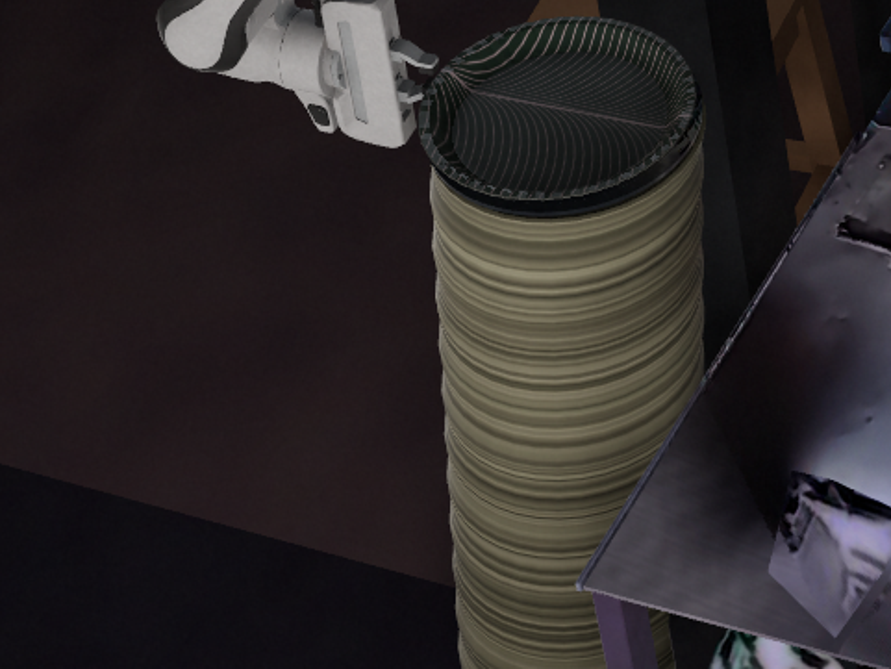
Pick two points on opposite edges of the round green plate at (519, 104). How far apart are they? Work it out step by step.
Real span ≈ 29.4 cm
Edge pixels: (419, 108), (694, 108)
Span in pixels = 694 − 419 = 275 px
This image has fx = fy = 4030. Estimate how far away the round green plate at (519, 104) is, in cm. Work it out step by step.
Distance from the camera = focal length × real span ÷ span in pixels = 4030 × 29.4 ÷ 275 = 430.8 cm
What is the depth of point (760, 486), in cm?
385.9
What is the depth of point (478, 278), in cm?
424.3
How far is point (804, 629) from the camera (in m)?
3.711
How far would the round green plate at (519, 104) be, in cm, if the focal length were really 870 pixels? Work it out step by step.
Distance from the camera = focal length × real span ÷ span in pixels = 870 × 29.4 ÷ 275 = 93.0 cm
